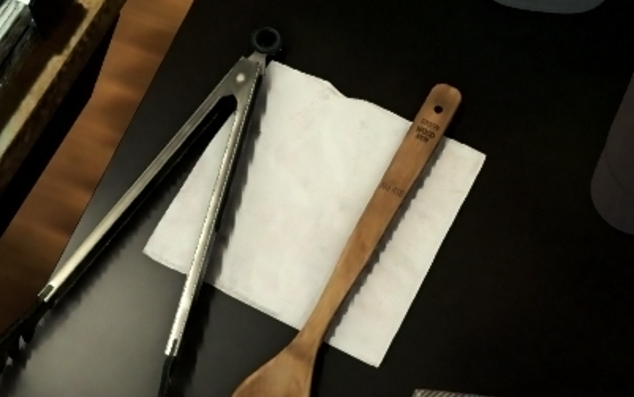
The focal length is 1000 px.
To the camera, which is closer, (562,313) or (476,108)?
(562,313)

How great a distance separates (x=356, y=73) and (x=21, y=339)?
0.29 metres

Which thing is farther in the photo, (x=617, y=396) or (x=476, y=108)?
(x=476, y=108)

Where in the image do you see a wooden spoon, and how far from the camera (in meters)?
(285, 381), 0.587 meters

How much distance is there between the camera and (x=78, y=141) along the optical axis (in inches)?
58.90

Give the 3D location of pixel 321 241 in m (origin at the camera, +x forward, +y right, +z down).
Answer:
(0.639, 0.003, 0.027)

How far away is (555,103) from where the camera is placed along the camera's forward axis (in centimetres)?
69.2

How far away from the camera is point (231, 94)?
665 millimetres

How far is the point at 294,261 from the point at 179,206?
0.276ft

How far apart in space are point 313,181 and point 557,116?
17.3cm

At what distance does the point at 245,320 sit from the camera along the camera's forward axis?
615 mm

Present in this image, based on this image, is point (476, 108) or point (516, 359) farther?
point (476, 108)

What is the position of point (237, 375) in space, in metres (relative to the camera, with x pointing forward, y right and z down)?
(0.600, -0.048, 0.106)

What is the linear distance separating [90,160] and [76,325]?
35.54 inches

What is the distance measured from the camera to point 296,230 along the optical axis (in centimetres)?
64.2

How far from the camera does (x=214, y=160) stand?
662mm

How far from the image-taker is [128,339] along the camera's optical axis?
1.993 ft

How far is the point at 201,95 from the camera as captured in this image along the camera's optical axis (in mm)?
685
